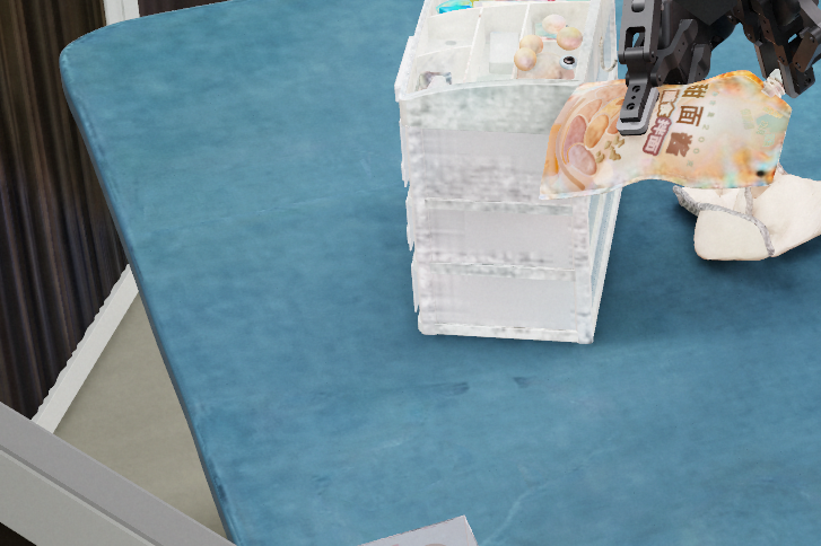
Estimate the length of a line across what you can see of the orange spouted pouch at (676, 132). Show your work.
Real span ≈ 17.2 cm
Opposite edges: (549, 140), (786, 126)
Apparent span = √((786 - 549)² + (140 - 126)²) = 237 px
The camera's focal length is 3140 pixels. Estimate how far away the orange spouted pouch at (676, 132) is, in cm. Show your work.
Depth = focal length · real span / apparent span = 3140 · 17.2 / 237 = 227.9 cm
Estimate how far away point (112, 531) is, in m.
0.808
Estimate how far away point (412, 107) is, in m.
2.345
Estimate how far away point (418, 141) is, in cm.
236.4
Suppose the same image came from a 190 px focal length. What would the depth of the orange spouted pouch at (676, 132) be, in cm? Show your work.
Depth = focal length · real span / apparent span = 190 · 17.2 / 237 = 13.8 cm
